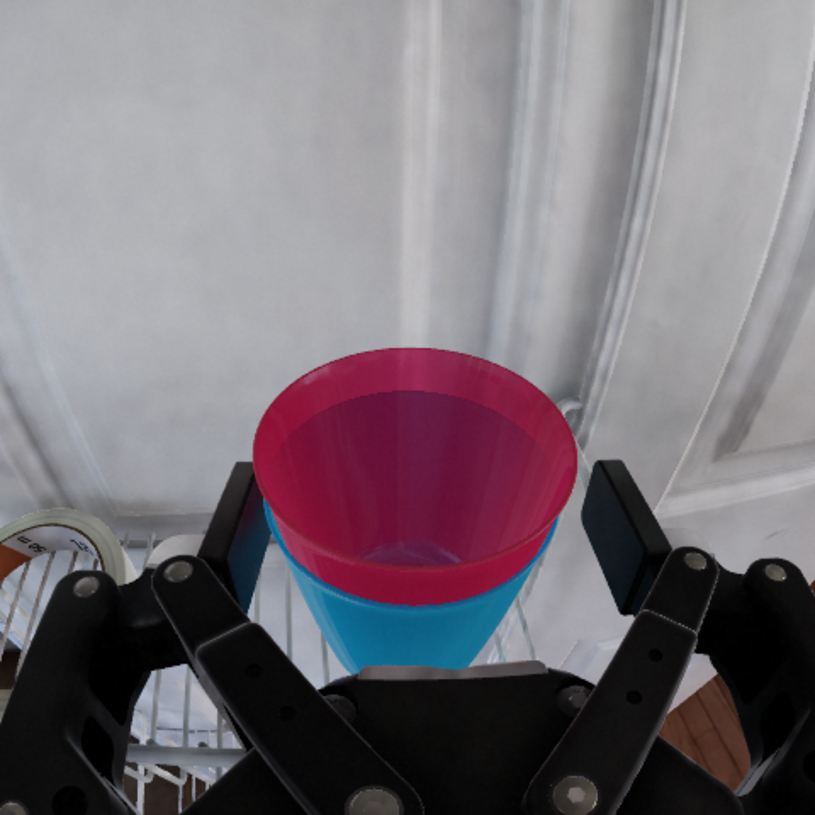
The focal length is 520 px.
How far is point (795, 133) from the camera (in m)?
0.135
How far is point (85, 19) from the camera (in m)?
0.097
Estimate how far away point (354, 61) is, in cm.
12.0
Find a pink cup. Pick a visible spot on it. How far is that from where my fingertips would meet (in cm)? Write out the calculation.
Where the fingertips would meet: pixel (430, 464), depth ~ 14.7 cm
Pink cup: pixel (466, 493), depth ~ 17.4 cm
Forward = object depth - fingertip depth = 17.4 - 14.7 = 2.7 cm
Right of the fingertips ~ 1.4 cm
Down from the fingertips ~ 1.3 cm
Straight-line distance = sqrt(forward**2 + right**2 + down**2) = sqrt(2.7**2 + 1.4**2 + 1.3**2) = 3.3 cm
